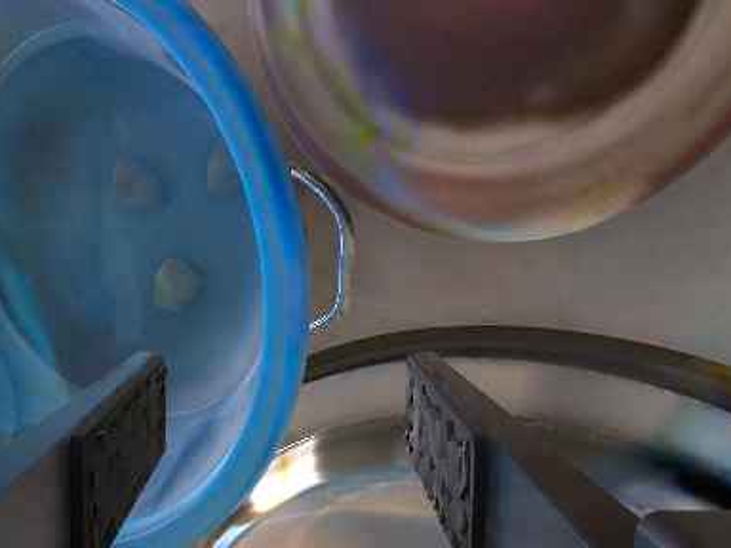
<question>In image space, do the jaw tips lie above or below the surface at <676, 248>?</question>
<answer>below</answer>
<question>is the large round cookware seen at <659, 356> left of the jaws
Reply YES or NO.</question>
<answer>NO</answer>
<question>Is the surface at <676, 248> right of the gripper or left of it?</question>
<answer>right</answer>
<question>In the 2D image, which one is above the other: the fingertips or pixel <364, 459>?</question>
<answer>the fingertips</answer>
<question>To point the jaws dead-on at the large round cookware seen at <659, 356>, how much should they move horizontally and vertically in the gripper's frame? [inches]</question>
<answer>right: 7 in and down: 1 in</answer>
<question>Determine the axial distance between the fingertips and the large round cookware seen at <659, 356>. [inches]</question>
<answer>6 in</answer>
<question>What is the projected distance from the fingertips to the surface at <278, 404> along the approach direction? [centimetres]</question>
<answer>8 cm</answer>
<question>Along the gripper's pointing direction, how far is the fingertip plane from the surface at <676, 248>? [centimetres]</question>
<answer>15 cm</answer>
